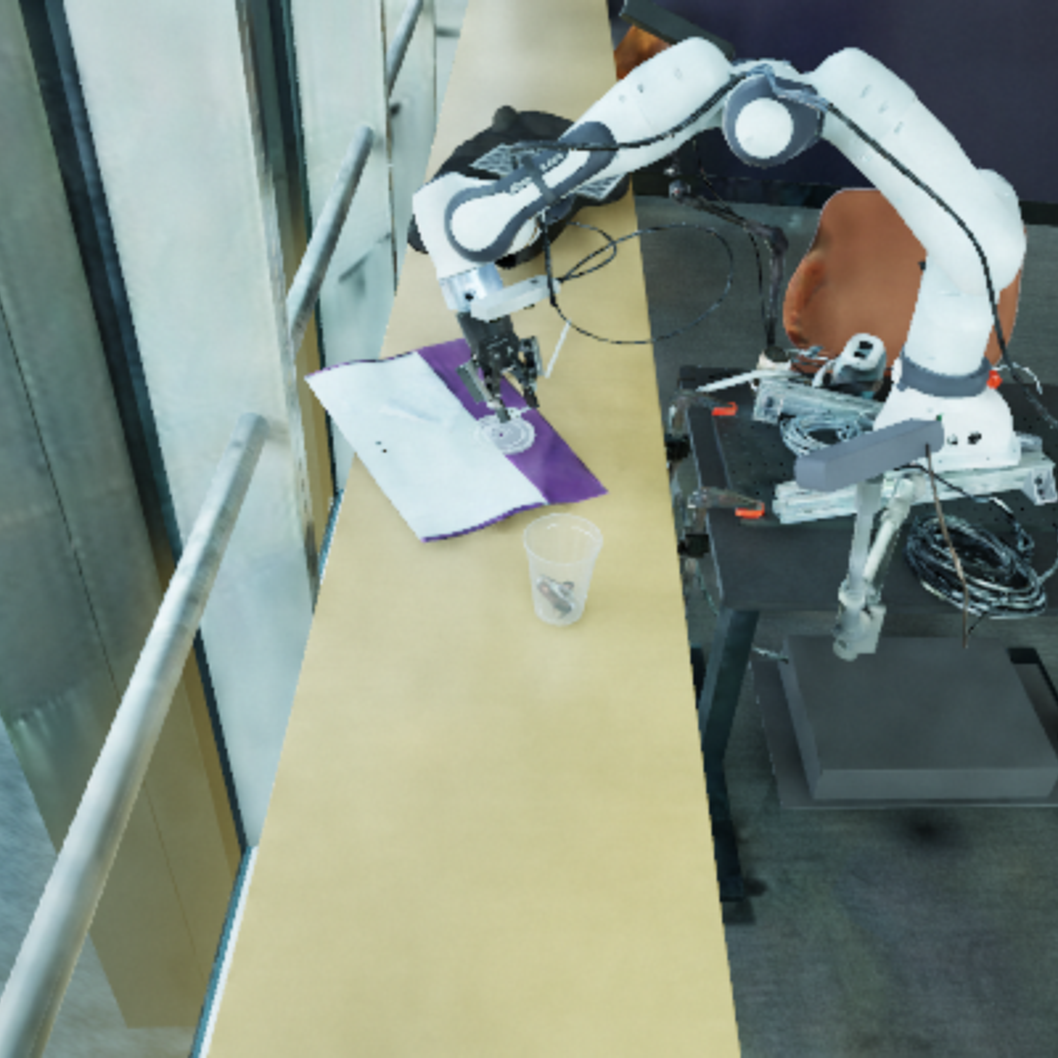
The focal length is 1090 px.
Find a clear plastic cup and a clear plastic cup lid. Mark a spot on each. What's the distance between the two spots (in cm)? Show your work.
Clear plastic cup: pixel (564, 543), depth ≈ 136.5 cm
Clear plastic cup lid: pixel (503, 445), depth ≈ 162.6 cm
Offset across the image ≈ 18.4 cm
Depth offset = 162.6 - 136.5 = 26.1 cm
Total distance = √(offset across the image² + depth offset²) = √(18.4² + 26.1²) = 31.9 cm
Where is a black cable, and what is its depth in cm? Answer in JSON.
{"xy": [1035, 583], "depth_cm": 148.5}
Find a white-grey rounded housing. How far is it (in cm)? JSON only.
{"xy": [866, 363], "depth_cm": 179.5}
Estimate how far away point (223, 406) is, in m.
1.320
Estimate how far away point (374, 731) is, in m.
1.198
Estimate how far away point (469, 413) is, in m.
1.689
